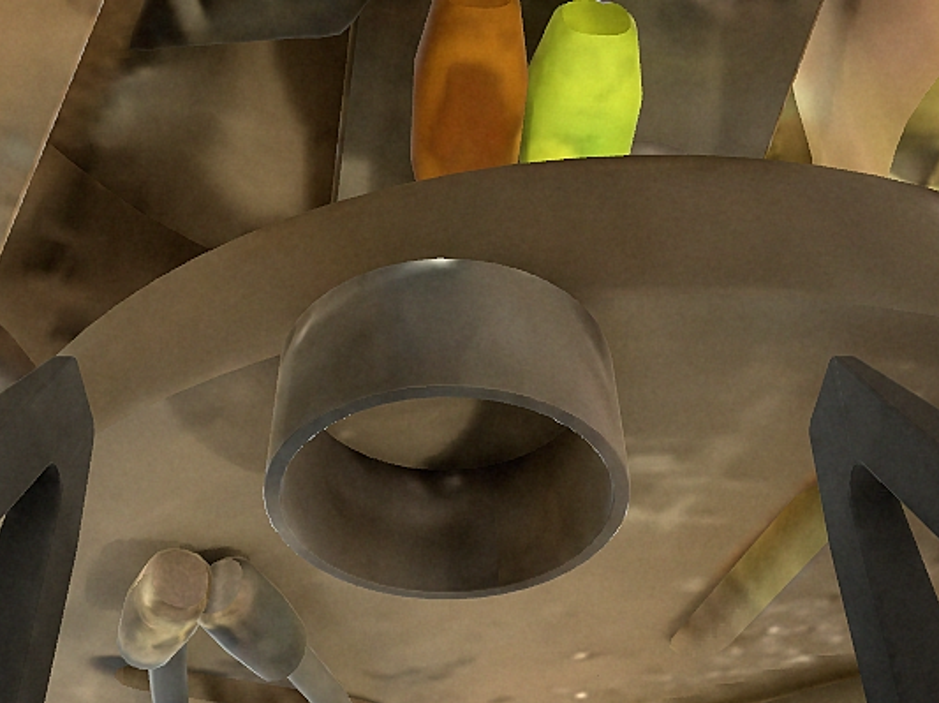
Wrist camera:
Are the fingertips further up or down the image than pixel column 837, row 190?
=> The fingertips are further down in the image.
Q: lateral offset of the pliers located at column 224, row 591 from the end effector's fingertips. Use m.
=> Best guess: 0.047 metres to the left.
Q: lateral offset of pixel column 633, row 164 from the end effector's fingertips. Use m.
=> Best guess: 0.036 metres to the right.
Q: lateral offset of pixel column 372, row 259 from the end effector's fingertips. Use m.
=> Best guess: 0.013 metres to the left.
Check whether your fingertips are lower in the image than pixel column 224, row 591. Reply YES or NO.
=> NO.
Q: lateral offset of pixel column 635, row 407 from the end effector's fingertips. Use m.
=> Best guess: 0.036 metres to the right.
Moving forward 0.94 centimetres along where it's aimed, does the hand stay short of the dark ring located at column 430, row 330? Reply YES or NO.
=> YES
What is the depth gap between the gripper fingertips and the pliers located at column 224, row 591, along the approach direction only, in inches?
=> Approximately 1.4 inches.
